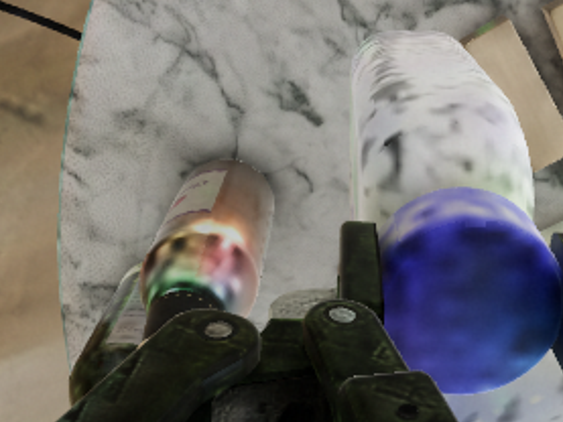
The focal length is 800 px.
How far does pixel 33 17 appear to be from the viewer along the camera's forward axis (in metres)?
0.667

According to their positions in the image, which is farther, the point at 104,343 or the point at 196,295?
the point at 104,343

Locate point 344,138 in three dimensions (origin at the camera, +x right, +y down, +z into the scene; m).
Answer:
(0.032, -0.037, 0.408)

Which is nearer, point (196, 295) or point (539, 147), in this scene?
point (196, 295)

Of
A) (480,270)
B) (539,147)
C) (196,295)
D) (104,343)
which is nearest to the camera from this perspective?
(480,270)

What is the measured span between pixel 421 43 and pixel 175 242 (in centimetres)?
13.3

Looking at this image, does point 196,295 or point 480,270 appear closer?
point 480,270

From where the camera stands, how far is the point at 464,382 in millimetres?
159

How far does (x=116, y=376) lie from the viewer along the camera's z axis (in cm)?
10.6

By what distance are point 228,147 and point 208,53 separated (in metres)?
0.049

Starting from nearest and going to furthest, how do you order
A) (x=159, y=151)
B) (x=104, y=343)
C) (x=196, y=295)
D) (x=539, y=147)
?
(x=196, y=295) < (x=104, y=343) < (x=539, y=147) < (x=159, y=151)

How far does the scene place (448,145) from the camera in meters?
0.167

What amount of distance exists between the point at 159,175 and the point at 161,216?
2.3cm

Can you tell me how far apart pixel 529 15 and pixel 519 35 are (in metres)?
0.011

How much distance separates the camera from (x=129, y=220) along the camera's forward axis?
0.432 m

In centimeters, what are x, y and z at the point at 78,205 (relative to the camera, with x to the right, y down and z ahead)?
(-10.6, -0.3, 43.1)

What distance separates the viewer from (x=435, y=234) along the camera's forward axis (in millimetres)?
147

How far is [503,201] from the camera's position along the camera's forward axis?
0.517 feet

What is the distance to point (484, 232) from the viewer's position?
0.479ft

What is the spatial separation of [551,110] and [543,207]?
0.196 ft

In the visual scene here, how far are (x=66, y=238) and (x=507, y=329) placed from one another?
326 mm

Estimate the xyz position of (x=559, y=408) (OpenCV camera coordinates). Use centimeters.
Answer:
(10.1, 7.2, 28.4)

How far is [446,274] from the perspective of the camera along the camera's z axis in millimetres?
150
